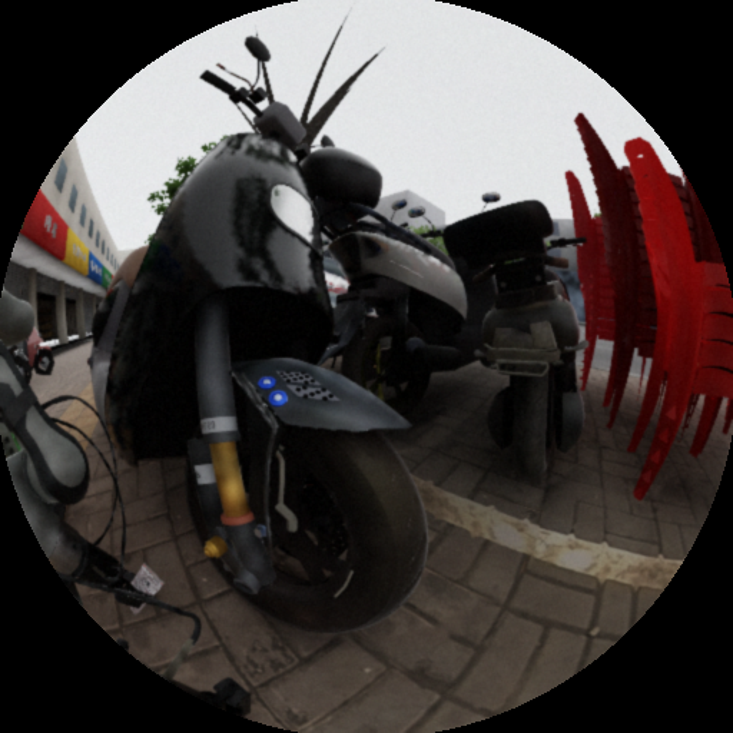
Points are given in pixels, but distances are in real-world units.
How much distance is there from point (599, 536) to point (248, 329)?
865mm

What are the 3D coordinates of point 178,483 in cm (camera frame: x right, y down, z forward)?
(-57.5, 35.7, 57.9)

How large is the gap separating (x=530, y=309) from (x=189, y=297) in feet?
2.154

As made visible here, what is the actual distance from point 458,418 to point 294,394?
0.963m

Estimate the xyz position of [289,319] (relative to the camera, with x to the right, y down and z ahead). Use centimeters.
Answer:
(-11.7, -7.1, 37.5)

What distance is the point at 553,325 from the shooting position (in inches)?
18.42

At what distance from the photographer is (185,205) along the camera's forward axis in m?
0.240

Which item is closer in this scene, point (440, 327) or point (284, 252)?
point (284, 252)

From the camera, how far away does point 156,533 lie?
380mm

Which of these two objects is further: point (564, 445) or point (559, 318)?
point (564, 445)

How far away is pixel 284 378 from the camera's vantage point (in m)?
0.253

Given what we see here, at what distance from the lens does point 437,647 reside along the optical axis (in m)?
0.216

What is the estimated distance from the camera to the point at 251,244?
10.52 inches

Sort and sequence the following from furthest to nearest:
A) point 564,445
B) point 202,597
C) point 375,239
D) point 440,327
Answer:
point 440,327 > point 375,239 > point 564,445 > point 202,597

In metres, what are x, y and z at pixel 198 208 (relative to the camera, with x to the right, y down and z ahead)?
(-0.223, -0.209, 0.243)

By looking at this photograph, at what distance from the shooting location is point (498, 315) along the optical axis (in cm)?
57.7

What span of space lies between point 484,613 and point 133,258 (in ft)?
4.155

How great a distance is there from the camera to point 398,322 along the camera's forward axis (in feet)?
2.999

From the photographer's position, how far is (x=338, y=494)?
251 millimetres

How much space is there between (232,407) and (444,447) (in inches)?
30.02

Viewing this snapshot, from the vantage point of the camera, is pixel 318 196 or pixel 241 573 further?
pixel 318 196

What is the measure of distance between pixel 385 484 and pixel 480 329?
4.300ft

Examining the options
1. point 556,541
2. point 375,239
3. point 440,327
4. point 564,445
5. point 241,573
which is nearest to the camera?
point 241,573
